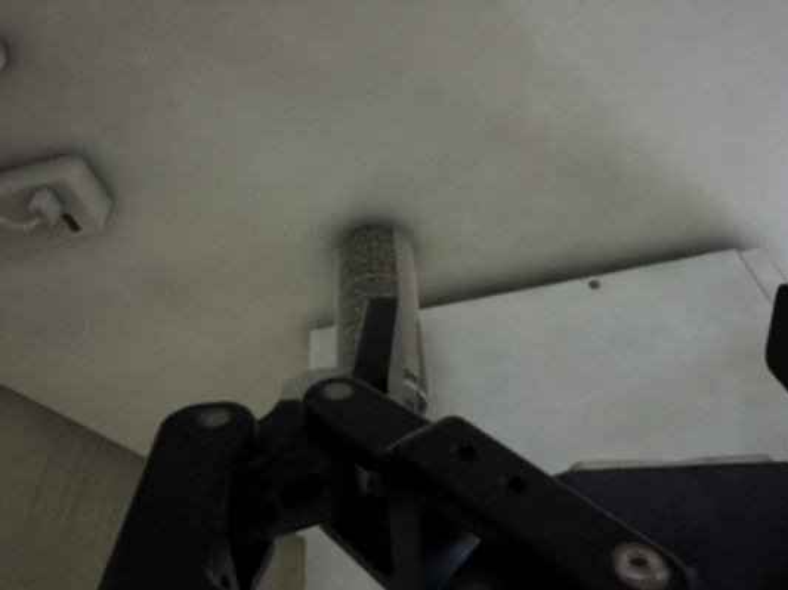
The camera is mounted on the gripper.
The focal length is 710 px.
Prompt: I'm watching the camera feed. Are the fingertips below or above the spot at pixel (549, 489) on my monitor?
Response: Above

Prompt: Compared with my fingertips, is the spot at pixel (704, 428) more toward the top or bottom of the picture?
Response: Bottom

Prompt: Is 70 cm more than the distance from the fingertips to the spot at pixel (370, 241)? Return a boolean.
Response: True

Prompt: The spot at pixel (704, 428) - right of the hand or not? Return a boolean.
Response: True

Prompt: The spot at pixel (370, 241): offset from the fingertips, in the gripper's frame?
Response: 8.2 cm left, 10.0 cm down, 31.5 cm forward

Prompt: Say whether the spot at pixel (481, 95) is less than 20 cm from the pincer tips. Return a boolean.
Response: False

